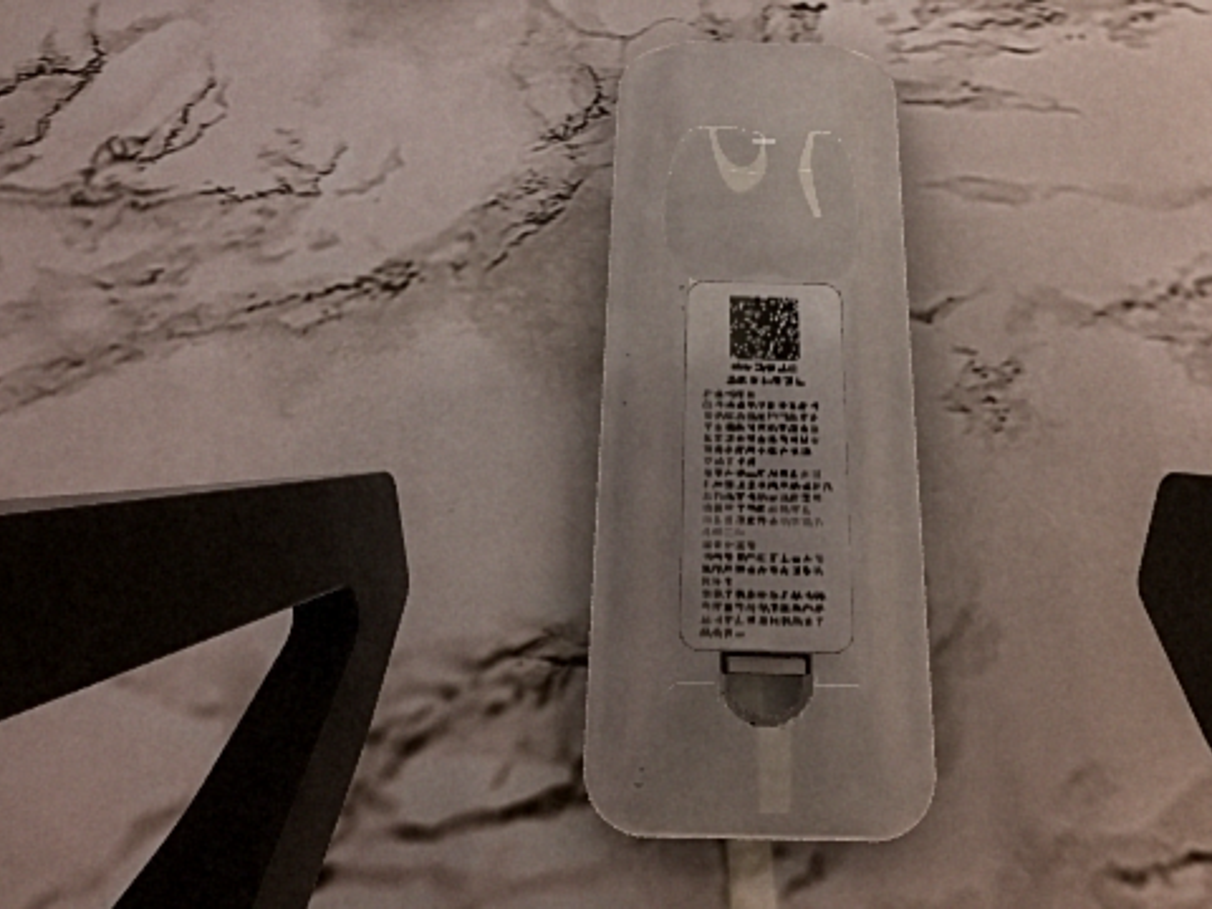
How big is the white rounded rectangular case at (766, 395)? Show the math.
Real size ≈ 12.8 cm
Edges: (758, 837), (774, 43)
Apparent size = √((774 − 758)² + (837 − 43)²) = 794 px
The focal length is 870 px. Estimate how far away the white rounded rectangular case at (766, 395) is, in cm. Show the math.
Depth = focal length × real size ÷ apparent size = 870 × 12.8 ÷ 794 = 14.0 cm
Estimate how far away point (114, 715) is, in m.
0.139
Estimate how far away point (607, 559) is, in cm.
13.2
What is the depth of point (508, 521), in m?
0.149
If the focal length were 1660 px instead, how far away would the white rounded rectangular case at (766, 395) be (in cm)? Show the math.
Depth = focal length × real size ÷ apparent size = 1660 × 12.8 ÷ 794 = 26.8 cm
